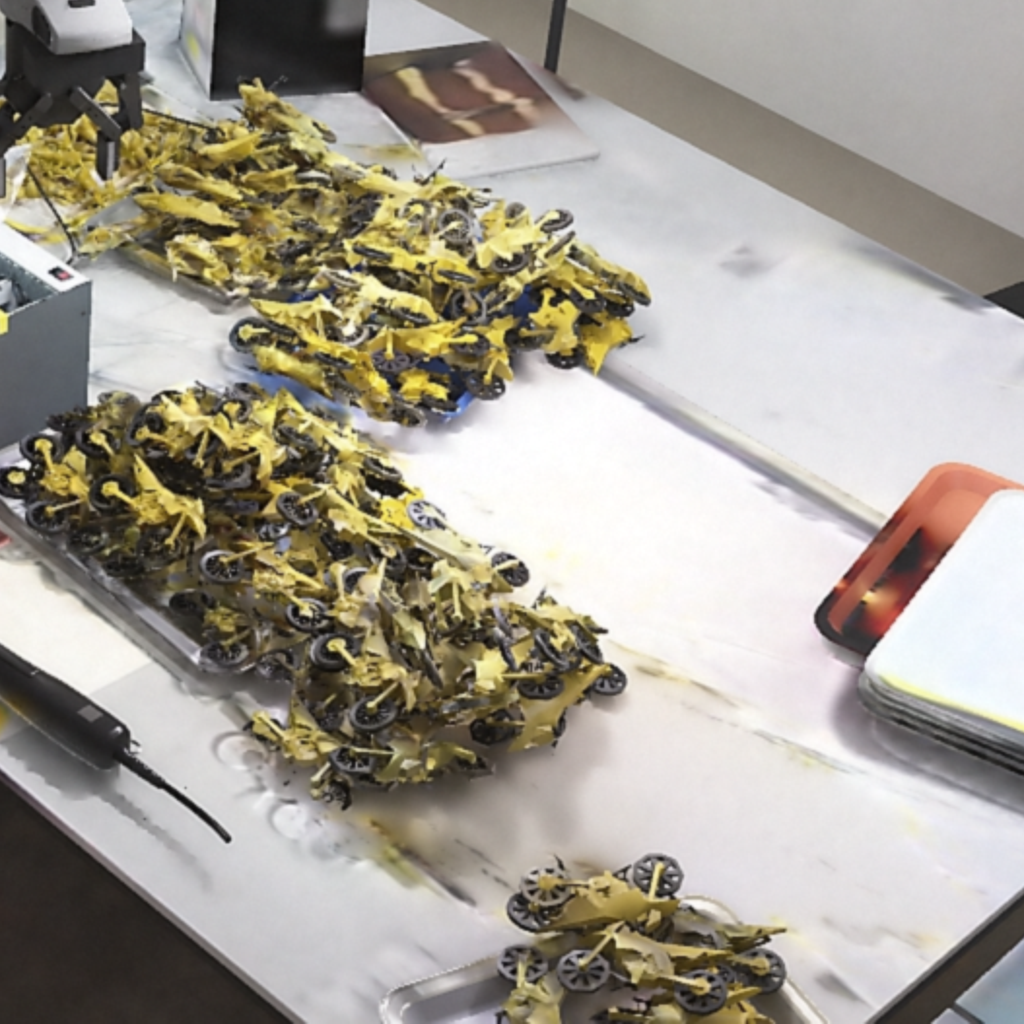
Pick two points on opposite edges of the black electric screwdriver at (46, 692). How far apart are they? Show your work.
True size ~ 4.0 cm
Edges: (27, 720), (57, 678)
Size in the image = sqrt((57 - 27)**2 + (720 - 678)**2) = 52 px
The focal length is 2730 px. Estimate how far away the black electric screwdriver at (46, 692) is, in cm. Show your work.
Depth = focal length * true size / size in the image = 2730 * 4.0 / 52 = 210.0 cm
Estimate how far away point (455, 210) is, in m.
2.621
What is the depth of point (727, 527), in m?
2.472
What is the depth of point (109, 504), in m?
2.343
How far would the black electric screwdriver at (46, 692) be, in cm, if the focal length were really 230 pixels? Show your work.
Depth = focal length * true size / size in the image = 230 * 4.0 / 52 = 17.7 cm
